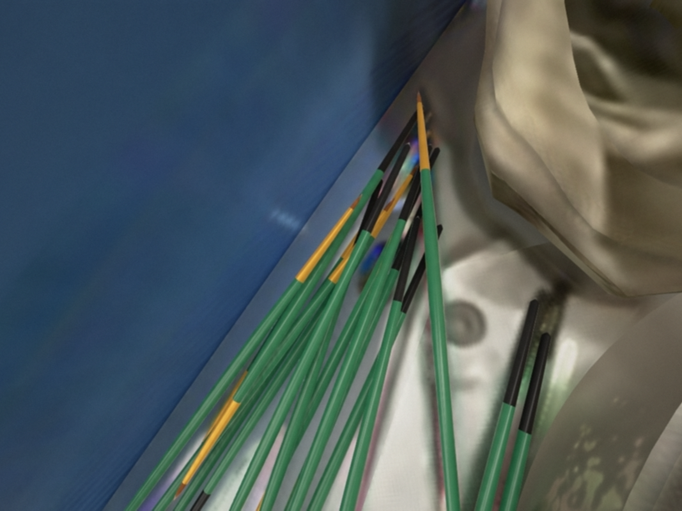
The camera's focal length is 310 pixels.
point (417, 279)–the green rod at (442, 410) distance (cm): 4
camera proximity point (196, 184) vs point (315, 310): point (196, 184)
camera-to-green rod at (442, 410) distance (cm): 8
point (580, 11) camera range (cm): 8
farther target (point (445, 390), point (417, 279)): point (417, 279)
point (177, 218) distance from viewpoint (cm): 7
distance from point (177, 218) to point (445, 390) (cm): 8
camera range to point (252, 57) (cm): 7
